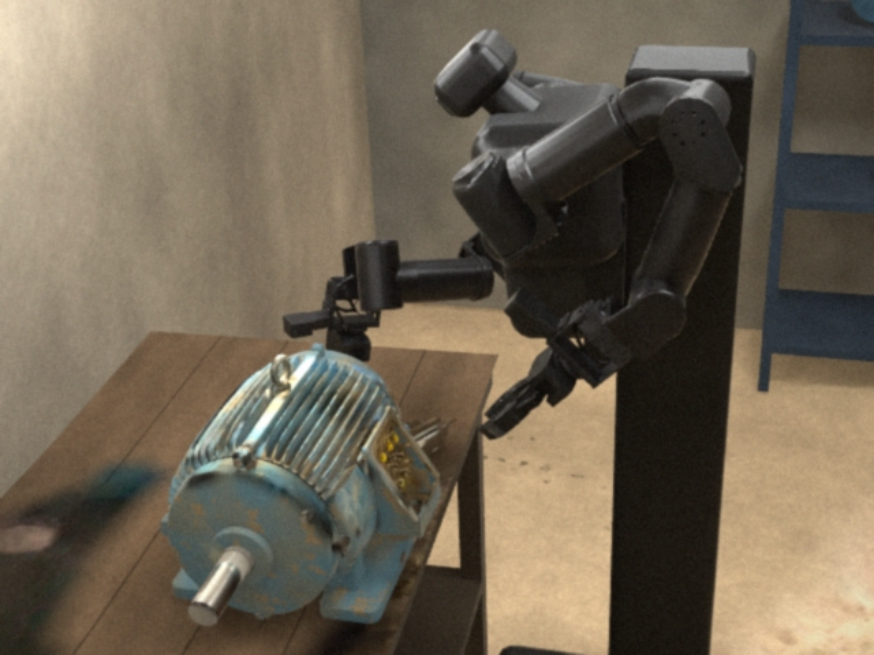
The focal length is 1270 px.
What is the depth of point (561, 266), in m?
1.935
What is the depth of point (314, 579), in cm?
184.6
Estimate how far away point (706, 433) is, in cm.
203.2
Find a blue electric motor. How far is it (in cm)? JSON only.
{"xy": [299, 505], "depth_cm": 179.4}
